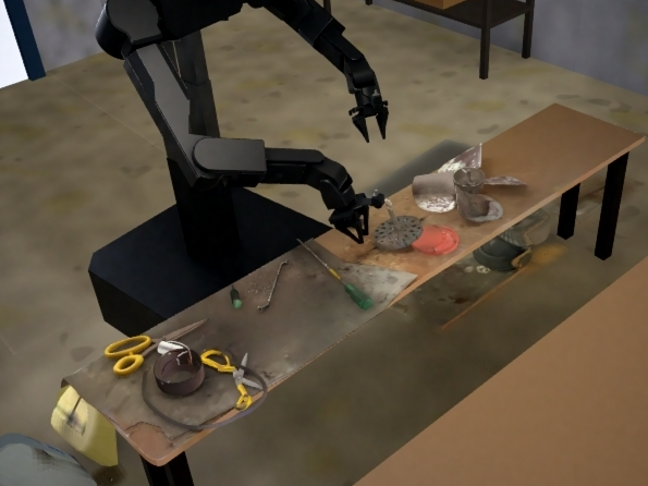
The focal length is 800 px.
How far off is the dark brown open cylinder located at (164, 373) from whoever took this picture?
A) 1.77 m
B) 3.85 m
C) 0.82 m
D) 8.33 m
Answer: A) 1.77 m
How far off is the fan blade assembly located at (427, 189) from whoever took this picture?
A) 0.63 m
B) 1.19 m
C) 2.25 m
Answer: C) 2.25 m
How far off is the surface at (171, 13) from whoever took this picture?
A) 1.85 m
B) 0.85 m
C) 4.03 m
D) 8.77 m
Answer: A) 1.85 m
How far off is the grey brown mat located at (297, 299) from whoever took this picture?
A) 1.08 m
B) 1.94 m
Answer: B) 1.94 m
